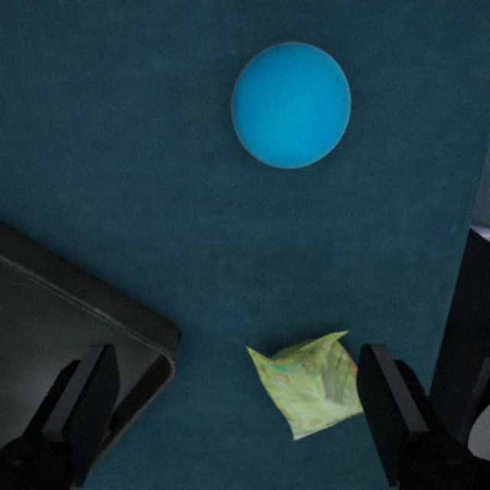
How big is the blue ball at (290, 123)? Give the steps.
Real size ≈ 6.1 cm
Edges: (290, 42), (290, 168)
Size in the image = 168 - 42 = 126 px
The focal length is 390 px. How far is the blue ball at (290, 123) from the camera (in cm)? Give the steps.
Depth = focal length · real size / size in the image = 390 · 6.1 / 126 = 18.9 cm
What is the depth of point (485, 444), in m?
0.33
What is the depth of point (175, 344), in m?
0.30
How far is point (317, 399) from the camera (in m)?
0.28
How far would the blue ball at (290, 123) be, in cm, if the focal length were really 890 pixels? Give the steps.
Depth = focal length · real size / size in the image = 890 · 6.1 / 126 = 43.1 cm
